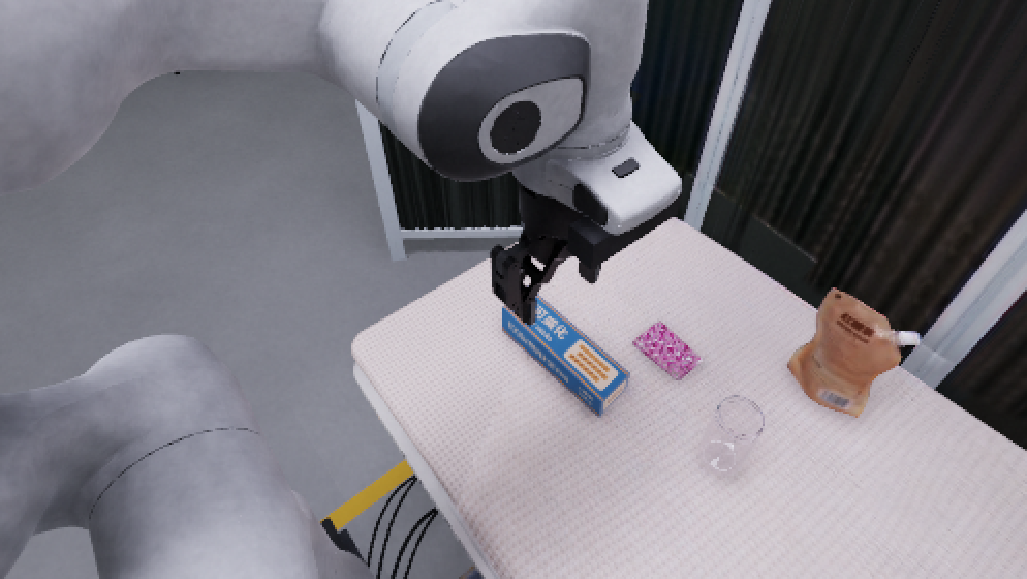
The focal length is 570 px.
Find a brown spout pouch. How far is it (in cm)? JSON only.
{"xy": [842, 379], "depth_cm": 74.5}
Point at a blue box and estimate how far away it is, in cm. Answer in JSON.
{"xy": [577, 356], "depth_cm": 81.5}
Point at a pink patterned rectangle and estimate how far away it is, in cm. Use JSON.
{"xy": [658, 350], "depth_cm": 85.8}
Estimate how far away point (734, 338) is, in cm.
88.0
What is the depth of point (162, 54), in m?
0.28
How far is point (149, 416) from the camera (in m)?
0.35
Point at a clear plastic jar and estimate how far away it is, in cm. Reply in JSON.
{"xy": [728, 449], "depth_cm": 67.7}
